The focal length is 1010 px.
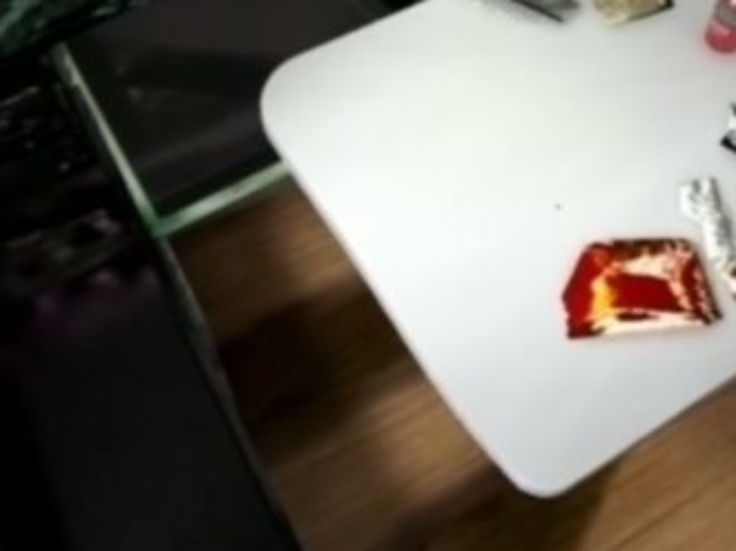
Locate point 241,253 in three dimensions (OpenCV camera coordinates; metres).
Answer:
(-0.271, -0.051, 2.246)

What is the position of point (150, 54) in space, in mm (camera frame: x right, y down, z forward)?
(-389, -397, 1837)

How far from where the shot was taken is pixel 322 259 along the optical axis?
2235mm

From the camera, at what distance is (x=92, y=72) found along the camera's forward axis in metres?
1.820

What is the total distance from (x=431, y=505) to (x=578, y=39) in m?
0.939

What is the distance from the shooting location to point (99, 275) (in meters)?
1.646

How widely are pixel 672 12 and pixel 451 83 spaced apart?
40.2 cm

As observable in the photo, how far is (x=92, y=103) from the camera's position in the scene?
187.2 cm

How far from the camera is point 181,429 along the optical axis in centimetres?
152.6

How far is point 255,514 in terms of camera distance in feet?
4.811

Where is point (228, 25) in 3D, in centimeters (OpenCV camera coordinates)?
(-25.6, -46.1, 186.7)

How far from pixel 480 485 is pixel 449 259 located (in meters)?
0.749

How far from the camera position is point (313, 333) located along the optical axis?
2157 mm

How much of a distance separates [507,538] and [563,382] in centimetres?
73.6

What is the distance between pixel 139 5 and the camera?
6.194 ft

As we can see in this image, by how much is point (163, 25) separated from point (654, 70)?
895 mm

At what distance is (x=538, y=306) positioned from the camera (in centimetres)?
136.5
